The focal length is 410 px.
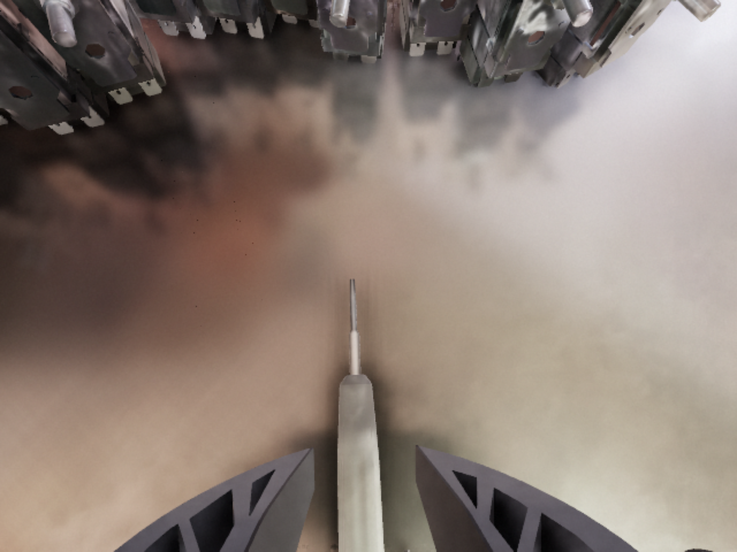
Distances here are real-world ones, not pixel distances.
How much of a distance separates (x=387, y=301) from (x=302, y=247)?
38 millimetres

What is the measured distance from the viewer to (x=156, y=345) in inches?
5.59

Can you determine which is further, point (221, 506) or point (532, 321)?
point (532, 321)

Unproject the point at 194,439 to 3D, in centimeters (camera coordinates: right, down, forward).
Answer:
(-5.8, 5.4, 13.4)

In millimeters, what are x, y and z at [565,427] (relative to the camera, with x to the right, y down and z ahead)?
(67, 51, 137)

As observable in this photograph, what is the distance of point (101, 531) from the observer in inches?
4.98

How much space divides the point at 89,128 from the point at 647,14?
21.0 cm

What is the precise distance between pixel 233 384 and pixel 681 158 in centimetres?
19.6

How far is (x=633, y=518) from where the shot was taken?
0.13 meters

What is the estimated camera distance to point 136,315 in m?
0.14

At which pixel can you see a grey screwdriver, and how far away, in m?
[359,428], 0.124 m

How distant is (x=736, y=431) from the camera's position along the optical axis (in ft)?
0.45

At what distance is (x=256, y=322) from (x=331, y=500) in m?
0.06

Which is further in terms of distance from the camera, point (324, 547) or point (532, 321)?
point (532, 321)

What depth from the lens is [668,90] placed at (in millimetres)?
176

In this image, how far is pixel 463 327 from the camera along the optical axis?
0.15 metres

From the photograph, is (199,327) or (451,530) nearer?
(451,530)

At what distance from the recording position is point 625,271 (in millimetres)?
153
